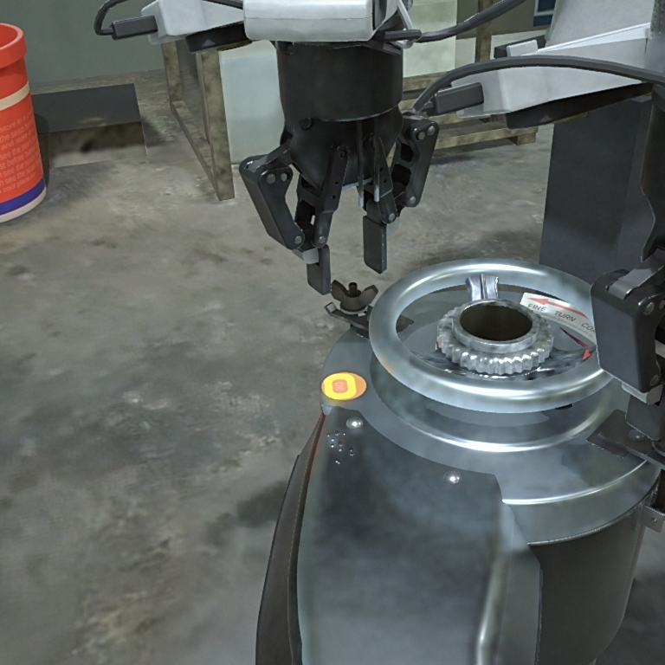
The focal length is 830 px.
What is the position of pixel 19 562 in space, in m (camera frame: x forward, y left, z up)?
(0.967, 0.365, -0.268)

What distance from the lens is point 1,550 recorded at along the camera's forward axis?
3.226 ft

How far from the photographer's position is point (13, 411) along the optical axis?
1202mm

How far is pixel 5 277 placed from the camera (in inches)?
60.44

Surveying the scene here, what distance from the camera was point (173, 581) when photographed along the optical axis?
934 millimetres

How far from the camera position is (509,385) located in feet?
1.470

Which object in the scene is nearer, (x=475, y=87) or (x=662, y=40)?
(x=662, y=40)

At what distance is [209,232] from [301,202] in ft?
3.755

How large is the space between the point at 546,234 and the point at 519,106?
69.0 cm

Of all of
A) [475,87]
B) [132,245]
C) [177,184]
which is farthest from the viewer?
[177,184]

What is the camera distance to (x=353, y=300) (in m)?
0.586

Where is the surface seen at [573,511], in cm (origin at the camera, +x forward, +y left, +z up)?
(44.9, -13.0, -9.7)

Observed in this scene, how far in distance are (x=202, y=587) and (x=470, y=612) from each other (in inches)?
23.83

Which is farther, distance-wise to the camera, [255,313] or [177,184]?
[177,184]

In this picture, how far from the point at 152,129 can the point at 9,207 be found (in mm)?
553

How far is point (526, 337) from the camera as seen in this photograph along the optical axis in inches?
19.34

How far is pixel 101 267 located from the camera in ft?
5.087

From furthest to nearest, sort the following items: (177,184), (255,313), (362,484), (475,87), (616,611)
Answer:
(177,184), (255,313), (616,611), (362,484), (475,87)

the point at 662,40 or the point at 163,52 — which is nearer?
the point at 662,40

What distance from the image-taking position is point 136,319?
4.576ft

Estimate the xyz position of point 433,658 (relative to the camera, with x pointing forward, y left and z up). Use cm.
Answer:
(36.1, -4.4, -14.2)

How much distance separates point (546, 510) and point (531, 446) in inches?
1.64

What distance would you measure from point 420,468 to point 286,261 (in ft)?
3.637
